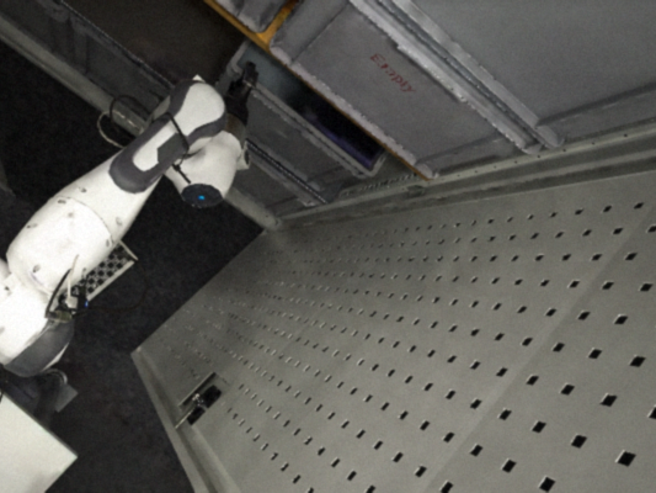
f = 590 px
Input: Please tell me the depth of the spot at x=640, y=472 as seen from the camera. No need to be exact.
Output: 36 cm
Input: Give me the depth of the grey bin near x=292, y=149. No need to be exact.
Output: 146 cm
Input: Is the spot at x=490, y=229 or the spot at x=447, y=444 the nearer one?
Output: the spot at x=447, y=444
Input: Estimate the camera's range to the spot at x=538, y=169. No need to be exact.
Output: 88 cm
